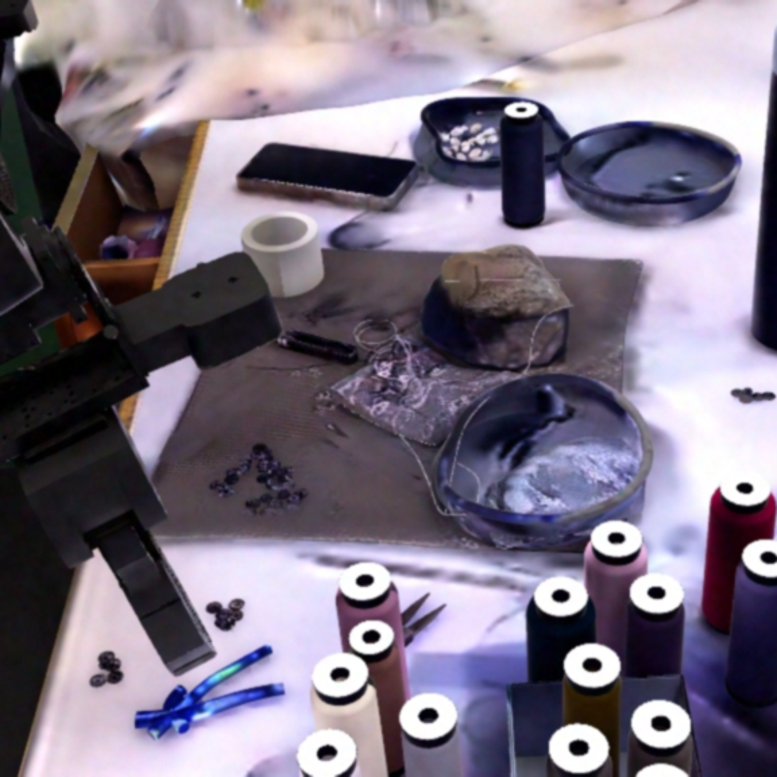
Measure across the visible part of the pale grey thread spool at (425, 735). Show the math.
True size ~ 2.8 cm
Opposite edges: (402, 738), (458, 733)
Apparent size = sqrt((458 - 402)**2 + (738 - 733)**2) = 56 px
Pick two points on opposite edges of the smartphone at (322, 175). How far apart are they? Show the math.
True size ~ 16.3 cm
Opposite edges: (244, 165), (410, 187)
Apparent size = sqrt((410 - 244)**2 + (187 - 165)**2) = 167 px
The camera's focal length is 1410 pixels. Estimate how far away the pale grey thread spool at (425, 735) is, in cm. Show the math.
Depth = focal length * true size / apparent size = 1410 * 2.8 / 56 = 70.5 cm
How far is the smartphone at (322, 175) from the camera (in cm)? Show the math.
Depth = focal length * true size / apparent size = 1410 * 16.3 / 167 = 137.6 cm
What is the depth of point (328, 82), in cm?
146.1
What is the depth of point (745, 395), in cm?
104.1
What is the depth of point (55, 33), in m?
1.58
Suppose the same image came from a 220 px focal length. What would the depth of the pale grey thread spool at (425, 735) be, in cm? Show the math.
Depth = focal length * true size / apparent size = 220 * 2.8 / 56 = 11.0 cm
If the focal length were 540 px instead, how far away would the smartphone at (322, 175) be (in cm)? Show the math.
Depth = focal length * true size / apparent size = 540 * 16.3 / 167 = 52.7 cm
